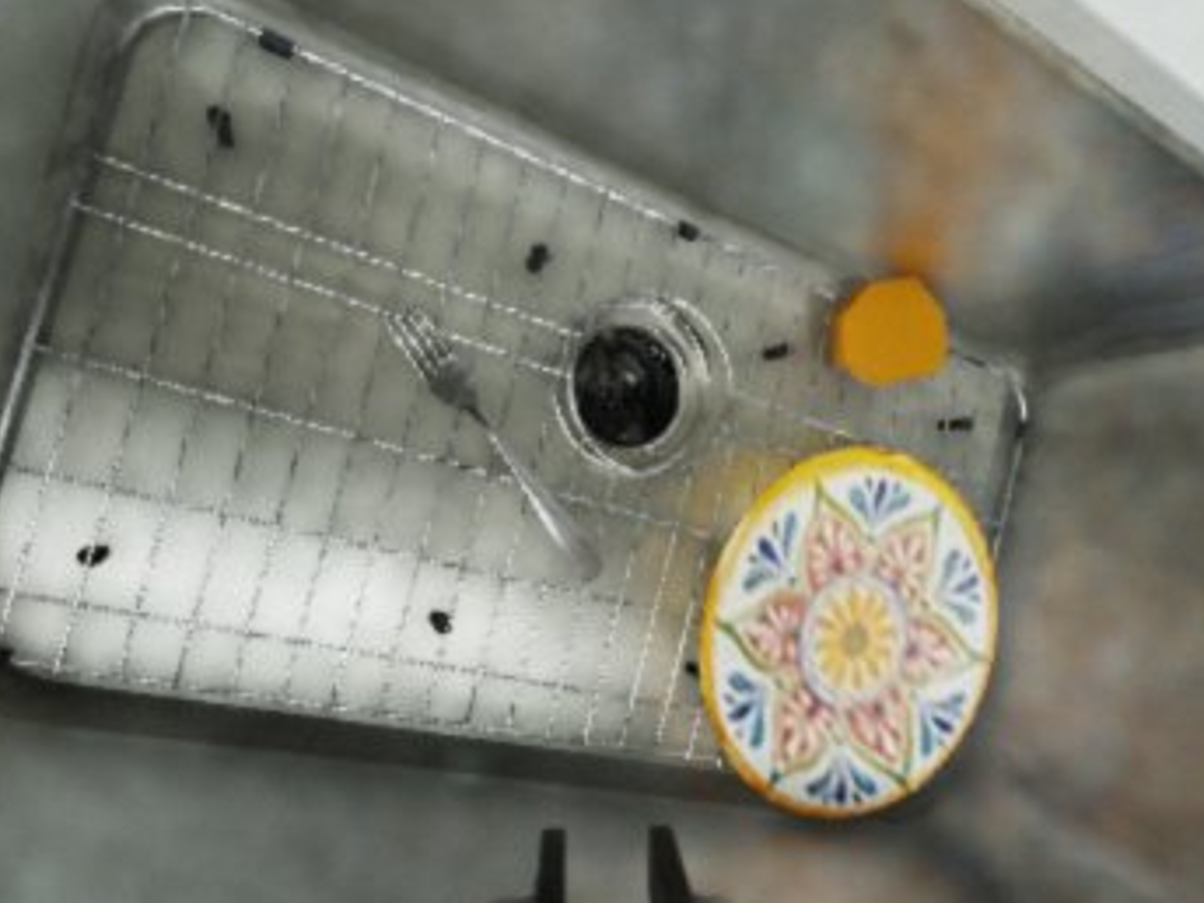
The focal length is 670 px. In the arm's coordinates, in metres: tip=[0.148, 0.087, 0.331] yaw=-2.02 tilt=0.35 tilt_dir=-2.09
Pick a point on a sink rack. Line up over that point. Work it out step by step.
Sink rack: at (442, 628)
Where the gripper would land: (446, 633)
Offset right in the picture: about -0.006 m
Offset up in the picture: about 0.010 m
Picture right, in the arm's axes = (cos(yaw), sin(yaw)) = (cos(-2.02), sin(-2.02)) = (-0.434, -0.901)
Picture up, in the arm's axes = (-sin(yaw), cos(yaw)) = (0.901, -0.434)
Move = offset right * picture right + offset up * picture up = -0.006 * (-0.434, -0.901) + 0.010 * (0.901, -0.434) = (0.012, 0.001) m
New position = tip + move = (0.148, 0.087) + (0.012, 0.001) = (0.160, 0.088) m
Length of the move = sqrt(0.012^2 + 0.001^2) = 0.012 m
Lined up already (within 0.02 m)? 0.012 < 0.02, so yes
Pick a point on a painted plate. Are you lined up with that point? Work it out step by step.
Painted plate: at (817, 708)
Where the gripper would land: (446, 633)
Offset right in the picture: about 0.267 m
Offset up in the picture: about -0.071 m
Picture right, in the arm's axes = (cos(yaw), sin(yaw)) = (cos(-2.02), sin(-2.02)) = (-0.434, -0.901)
Picture up, in the arm's axes = (-sin(yaw), cos(yaw)) = (0.901, -0.434)
Move = offset right * picture right + offset up * picture up = 0.267 * (-0.434, -0.901) + (-0.071) * (0.901, -0.434) = (-0.180, -0.210) m
New position = tip + move = (0.148, 0.087) + (-0.180, -0.210) = (-0.032, -0.123) m
Length of the move = sqrt((-0.180)^2 + (-0.210)^2) = 0.277 m
Lined up (within 0.02 m)? 0.277 >= 0.02, so no
